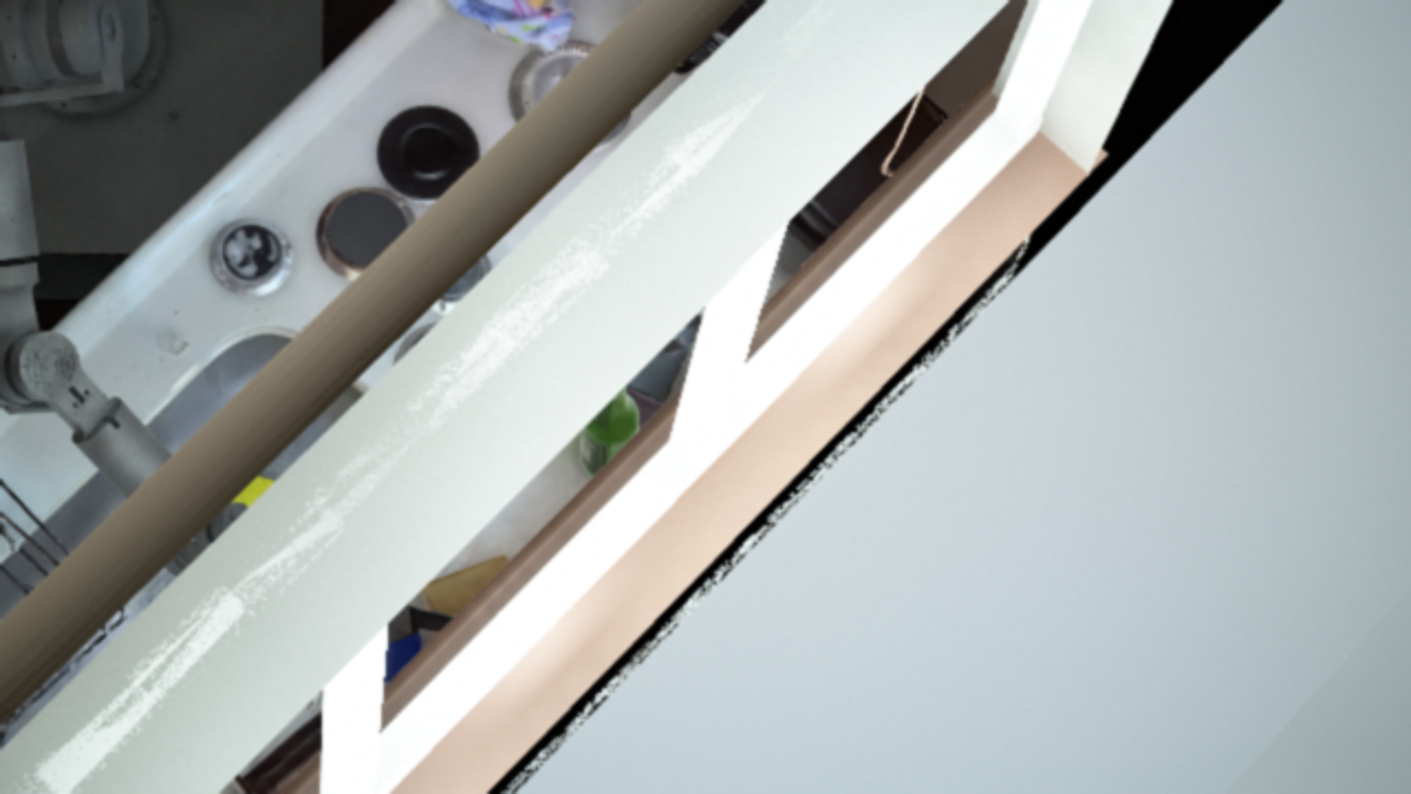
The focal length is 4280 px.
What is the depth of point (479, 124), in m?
4.652
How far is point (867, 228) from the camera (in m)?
4.272
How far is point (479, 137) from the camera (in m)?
4.647
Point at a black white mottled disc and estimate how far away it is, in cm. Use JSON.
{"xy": [248, 254], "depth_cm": 455.4}
